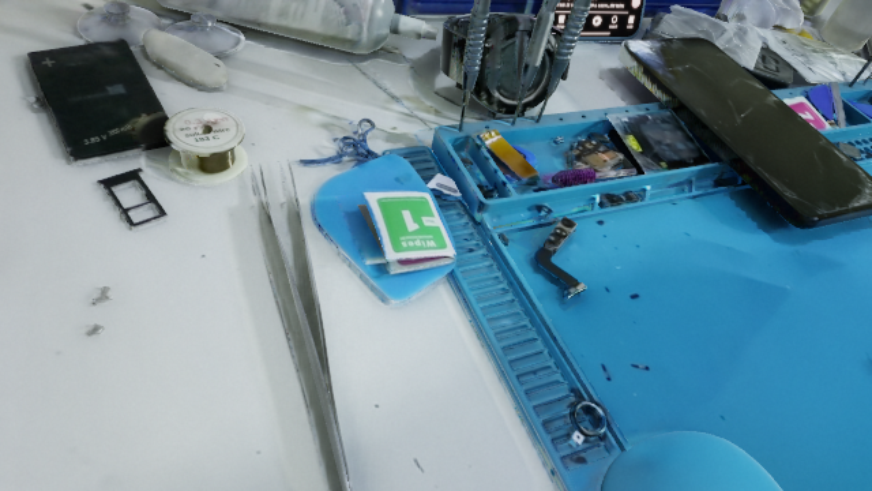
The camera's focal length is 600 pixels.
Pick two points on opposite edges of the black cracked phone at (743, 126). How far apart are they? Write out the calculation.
Real span ~ 16.5 cm
Edge pixels: (640, 39), (854, 219)
Span in pixels = sqrt((854 - 640)**2 + (219 - 39)**2) = 280 px
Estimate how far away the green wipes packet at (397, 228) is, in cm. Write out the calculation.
Real span ~ 2.9 cm
Edge pixels: (376, 239), (437, 211)
Span in pixels = sqrt((437 - 376)**2 + (239 - 211)**2) = 67 px
Distance from the camera = focal length * real span / span in pixels = 600 * 2.9 / 67 = 26.0 cm
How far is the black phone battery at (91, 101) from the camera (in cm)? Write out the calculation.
Real span ~ 4.8 cm
Edge pixels: (53, 118), (146, 78)
Span in pixels = sqrt((146 - 53)**2 + (118 - 78)**2) = 101 px
Distance from the camera = focal length * real span / span in pixels = 600 * 4.8 / 101 = 28.5 cm
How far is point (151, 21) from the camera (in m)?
0.340
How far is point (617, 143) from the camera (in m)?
0.335
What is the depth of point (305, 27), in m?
0.338
